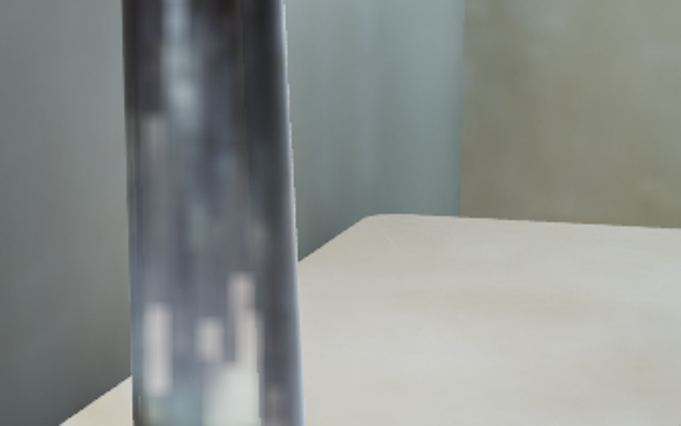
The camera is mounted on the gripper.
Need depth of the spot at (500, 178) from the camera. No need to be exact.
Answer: 1.3 m
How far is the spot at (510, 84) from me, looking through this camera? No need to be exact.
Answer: 1.2 m
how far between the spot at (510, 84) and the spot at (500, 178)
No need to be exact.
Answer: 0.1 m
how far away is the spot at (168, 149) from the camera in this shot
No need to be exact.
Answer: 0.1 m
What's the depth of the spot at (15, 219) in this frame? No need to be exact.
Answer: 0.4 m
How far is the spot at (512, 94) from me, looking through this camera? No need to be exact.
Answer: 1.2 m
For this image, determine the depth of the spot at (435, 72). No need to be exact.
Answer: 1.1 m
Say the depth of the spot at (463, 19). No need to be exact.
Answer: 1.2 m
